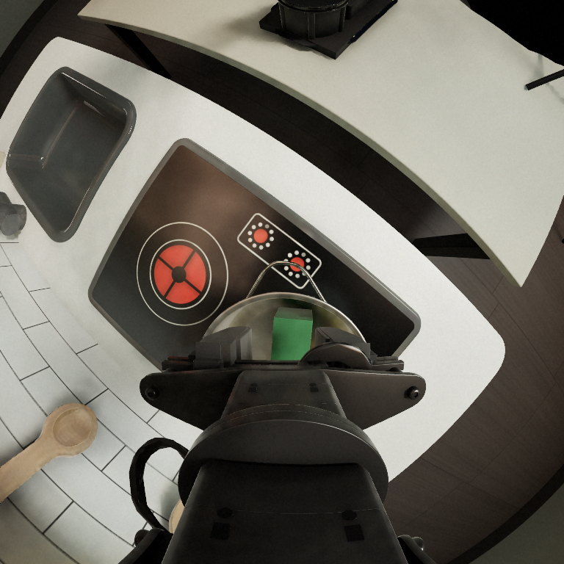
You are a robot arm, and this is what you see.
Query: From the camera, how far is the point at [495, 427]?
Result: About 0.769 meters.
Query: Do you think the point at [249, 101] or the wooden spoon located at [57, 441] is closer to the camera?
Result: The wooden spoon located at [57, 441] is the nearer one.
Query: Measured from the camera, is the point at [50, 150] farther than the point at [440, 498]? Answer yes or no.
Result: No.
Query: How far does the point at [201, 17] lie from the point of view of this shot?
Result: Around 0.305 meters.
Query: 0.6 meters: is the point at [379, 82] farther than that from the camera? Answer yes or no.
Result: No.
